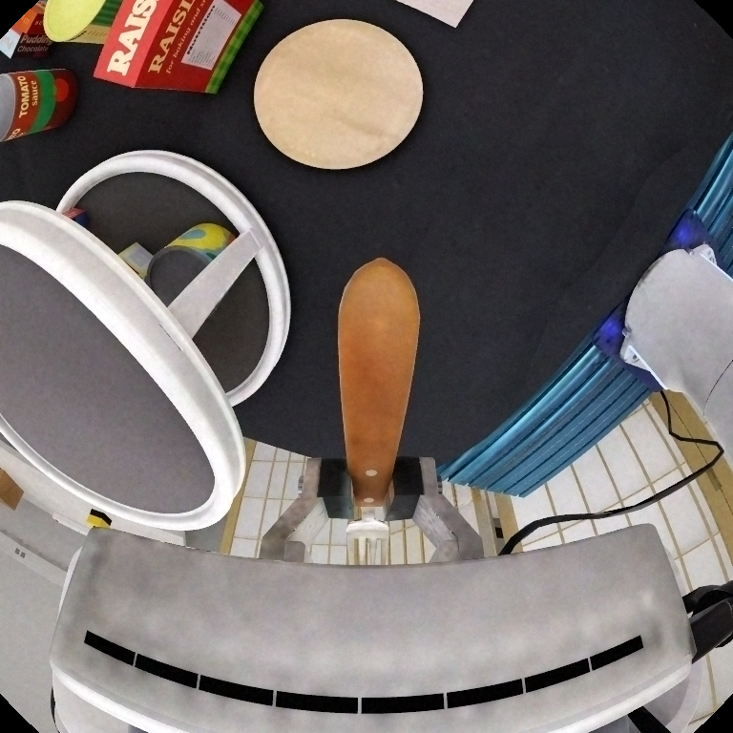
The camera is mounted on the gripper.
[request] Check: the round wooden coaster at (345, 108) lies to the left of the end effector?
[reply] yes
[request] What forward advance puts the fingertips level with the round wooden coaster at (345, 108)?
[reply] 20.2 centimetres
